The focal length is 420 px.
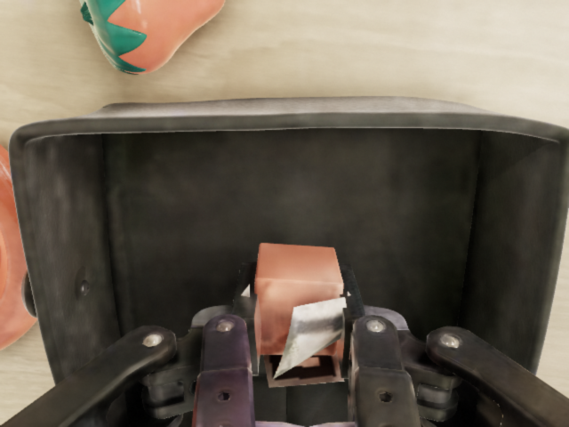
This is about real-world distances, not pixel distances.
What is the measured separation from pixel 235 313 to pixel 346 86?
10.7 cm

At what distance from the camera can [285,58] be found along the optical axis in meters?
0.175

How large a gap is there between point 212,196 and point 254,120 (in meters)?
0.073

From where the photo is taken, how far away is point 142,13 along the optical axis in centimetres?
13.2

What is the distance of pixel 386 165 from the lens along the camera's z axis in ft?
0.600

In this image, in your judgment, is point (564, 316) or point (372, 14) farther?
point (564, 316)

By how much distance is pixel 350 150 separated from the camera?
18.2cm

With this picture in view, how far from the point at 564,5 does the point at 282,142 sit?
125 millimetres

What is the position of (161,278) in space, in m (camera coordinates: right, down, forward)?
(-0.057, 0.030, 0.196)

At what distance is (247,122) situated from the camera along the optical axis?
0.119 meters

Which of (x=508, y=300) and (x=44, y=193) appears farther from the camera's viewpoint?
(x=508, y=300)

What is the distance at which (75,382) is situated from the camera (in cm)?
9.4

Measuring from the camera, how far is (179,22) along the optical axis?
0.477 feet

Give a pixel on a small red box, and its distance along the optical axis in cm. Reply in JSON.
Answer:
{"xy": [309, 318], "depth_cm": 12.7}

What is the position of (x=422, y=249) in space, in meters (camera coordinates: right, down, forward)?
(0.063, 0.016, 0.193)

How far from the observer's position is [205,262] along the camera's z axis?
0.194 m

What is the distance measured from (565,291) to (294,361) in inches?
6.19

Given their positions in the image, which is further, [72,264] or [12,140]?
[72,264]
